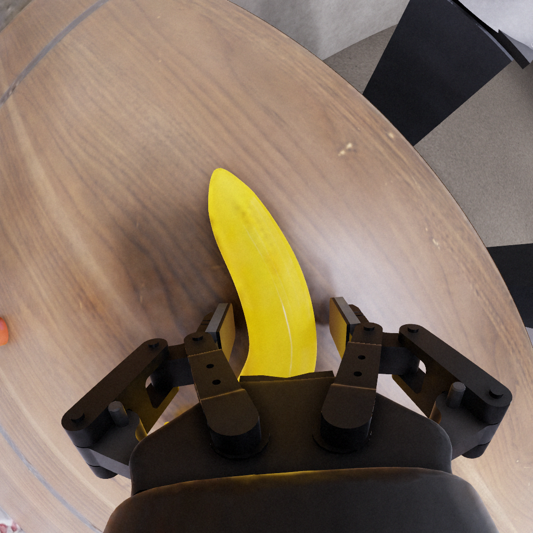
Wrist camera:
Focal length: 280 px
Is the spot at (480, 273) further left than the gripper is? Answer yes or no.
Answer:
No
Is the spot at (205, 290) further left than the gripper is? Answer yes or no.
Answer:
Yes
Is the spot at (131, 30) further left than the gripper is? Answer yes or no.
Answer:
Yes
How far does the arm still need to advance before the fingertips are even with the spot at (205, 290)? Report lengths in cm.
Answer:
Around 1.2 cm forward.
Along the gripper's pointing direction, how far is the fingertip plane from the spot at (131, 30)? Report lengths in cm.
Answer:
I'd say 6.9 cm.
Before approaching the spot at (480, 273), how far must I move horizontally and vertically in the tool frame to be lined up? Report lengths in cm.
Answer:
It's 14.4 cm right and 2.2 cm up in the gripper's frame.
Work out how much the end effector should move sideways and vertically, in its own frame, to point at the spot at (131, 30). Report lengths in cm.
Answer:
Aligning the claw with the spot at (131, 30) in the gripper's own frame takes 13.1 cm left and 23.0 cm up.
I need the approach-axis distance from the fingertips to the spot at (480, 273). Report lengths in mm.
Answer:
Approx. 13 mm.
